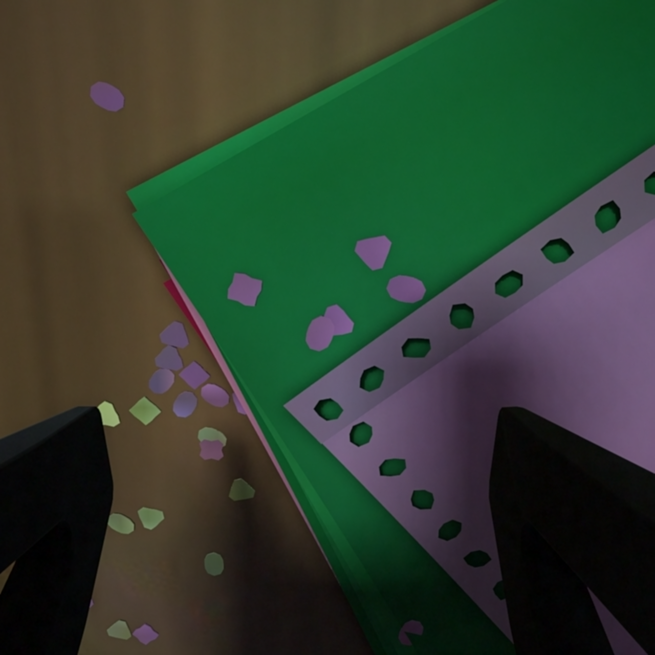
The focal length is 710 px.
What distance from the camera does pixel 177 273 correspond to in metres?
0.126

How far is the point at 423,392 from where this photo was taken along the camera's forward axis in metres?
0.132

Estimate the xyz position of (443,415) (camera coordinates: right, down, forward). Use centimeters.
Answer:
(2.2, 1.7, 13.4)

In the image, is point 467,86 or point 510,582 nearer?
point 510,582

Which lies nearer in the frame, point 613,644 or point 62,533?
point 62,533

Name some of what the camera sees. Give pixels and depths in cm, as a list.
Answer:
- green sheets (374, 605): 15.5 cm
- pink punched paper (522, 257): 12.3 cm

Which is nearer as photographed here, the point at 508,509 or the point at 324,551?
the point at 508,509

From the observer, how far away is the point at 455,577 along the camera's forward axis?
14.8 centimetres

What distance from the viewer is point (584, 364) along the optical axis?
131 mm

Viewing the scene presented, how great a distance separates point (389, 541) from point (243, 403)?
0.043 metres

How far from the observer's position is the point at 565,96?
117mm

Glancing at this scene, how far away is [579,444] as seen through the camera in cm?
6.9

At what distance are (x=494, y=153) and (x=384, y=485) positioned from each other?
66mm

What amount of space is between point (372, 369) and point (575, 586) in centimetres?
6.5

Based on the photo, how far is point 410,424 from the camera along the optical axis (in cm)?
13.4

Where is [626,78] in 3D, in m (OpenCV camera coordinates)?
(0.049, -0.041, 0.116)

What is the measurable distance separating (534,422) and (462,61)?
65mm

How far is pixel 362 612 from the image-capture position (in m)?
0.156
